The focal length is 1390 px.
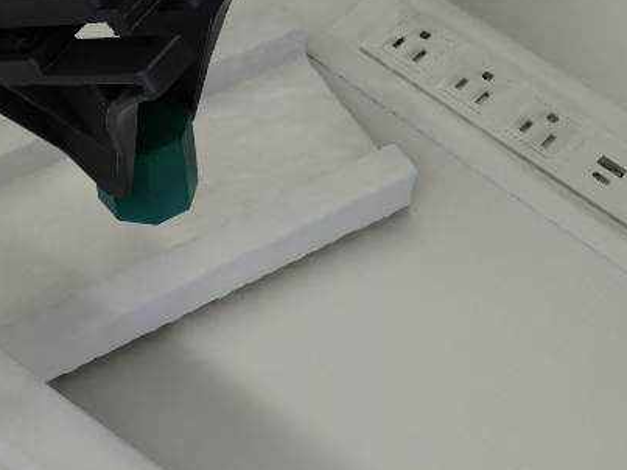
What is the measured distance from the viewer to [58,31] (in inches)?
18.03

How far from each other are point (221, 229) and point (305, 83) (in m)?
0.102

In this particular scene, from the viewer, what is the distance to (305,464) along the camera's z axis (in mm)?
552

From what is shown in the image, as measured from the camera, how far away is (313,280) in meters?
0.599

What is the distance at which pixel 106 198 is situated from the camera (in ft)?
1.817

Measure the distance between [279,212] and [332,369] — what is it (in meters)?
0.069

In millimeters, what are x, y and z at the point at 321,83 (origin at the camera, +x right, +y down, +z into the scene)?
(4, -71, 646)

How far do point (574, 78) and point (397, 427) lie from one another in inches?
8.25

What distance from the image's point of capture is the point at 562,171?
63.5cm

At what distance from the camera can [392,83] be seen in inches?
26.05

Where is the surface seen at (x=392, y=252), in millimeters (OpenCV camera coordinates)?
(35, 8, 610)

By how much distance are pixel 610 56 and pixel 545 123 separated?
6.1 cm

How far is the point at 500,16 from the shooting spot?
2.268 ft

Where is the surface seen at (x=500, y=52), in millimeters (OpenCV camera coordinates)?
(91, -89, 677)

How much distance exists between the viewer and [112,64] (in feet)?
1.428

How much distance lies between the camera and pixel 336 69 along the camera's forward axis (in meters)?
0.664
